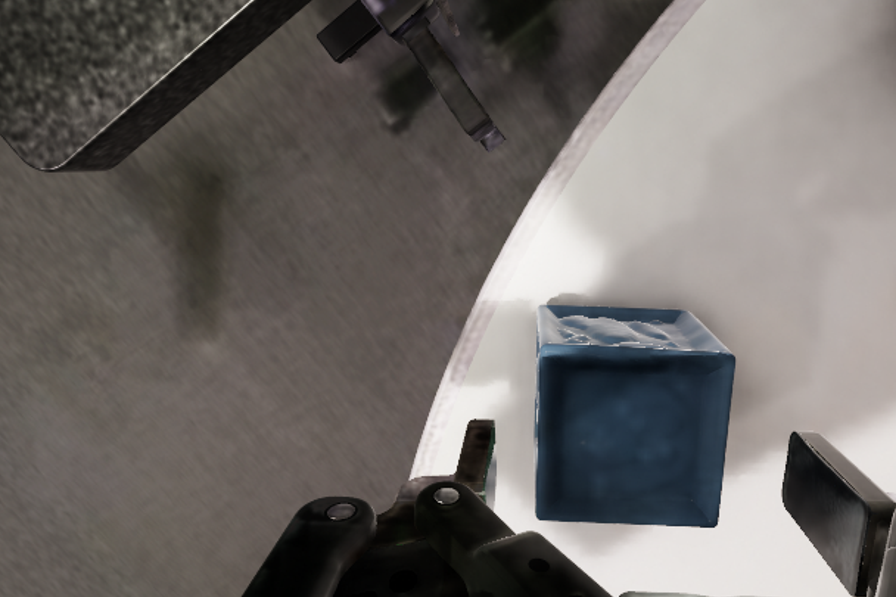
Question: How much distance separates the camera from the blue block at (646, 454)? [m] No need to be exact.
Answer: Relative to the camera, the blue block at (646, 454) sits at a depth of 0.17 m.

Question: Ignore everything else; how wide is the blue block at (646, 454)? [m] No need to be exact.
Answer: The width of the blue block at (646, 454) is 0.05 m.

